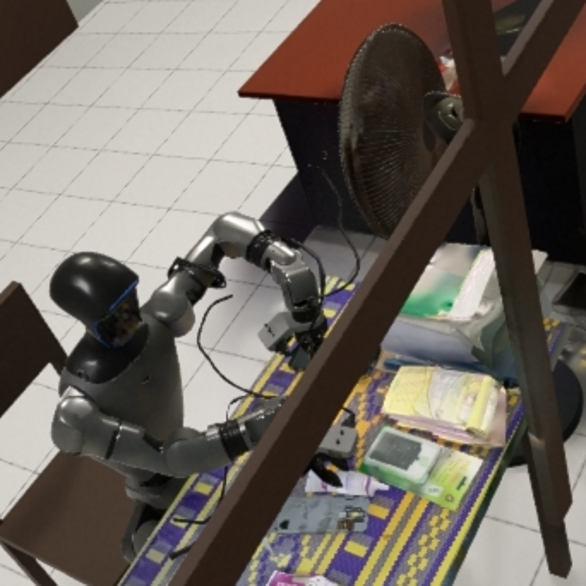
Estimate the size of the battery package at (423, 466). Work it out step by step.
Actual size ≈ 18.7 cm
Endpoints: (372, 445), (469, 486)
Size in the image = √((469 - 372)² + (486 - 445)²) = 105 px
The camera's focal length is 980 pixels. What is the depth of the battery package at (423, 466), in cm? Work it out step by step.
Distance = focal length × actual size / size in the image = 980 × 18.7 / 105 = 174.5 cm
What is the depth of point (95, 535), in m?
2.240
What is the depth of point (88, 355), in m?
1.610
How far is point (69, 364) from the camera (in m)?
1.623
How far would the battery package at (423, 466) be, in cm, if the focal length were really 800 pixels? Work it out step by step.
Distance = focal length × actual size / size in the image = 800 × 18.7 / 105 = 142.5 cm
